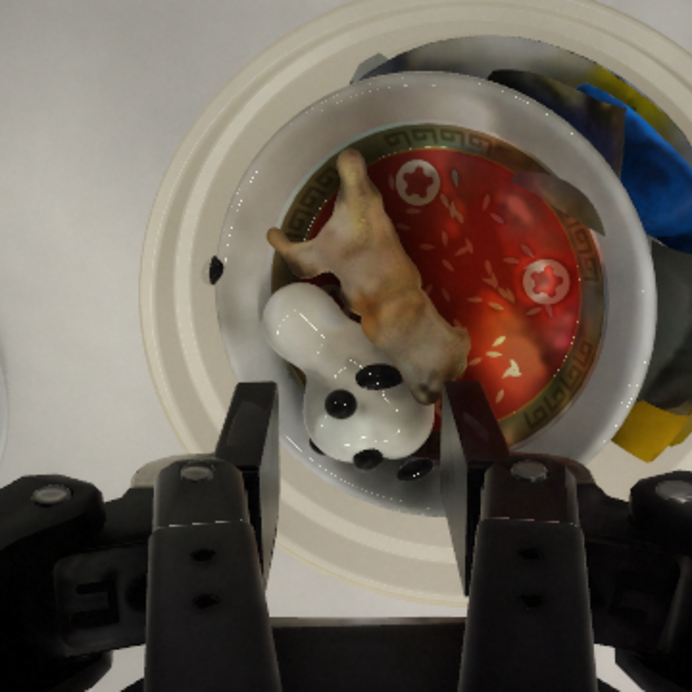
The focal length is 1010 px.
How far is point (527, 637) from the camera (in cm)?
9.2
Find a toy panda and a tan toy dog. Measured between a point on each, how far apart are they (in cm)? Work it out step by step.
Toy panda: at (348, 379), depth ≈ 19.2 cm
Tan toy dog: at (402, 318), depth ≈ 18.6 cm
Offset in the image plane ≈ 1.5 cm
Depth offset = 19.2 - 18.6 = 0.6 cm
Distance = √(offset in the image plane² + depth offset²) = √(1.5² + 0.6²) = 1.6 cm
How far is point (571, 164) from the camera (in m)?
0.17
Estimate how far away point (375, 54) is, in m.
0.21
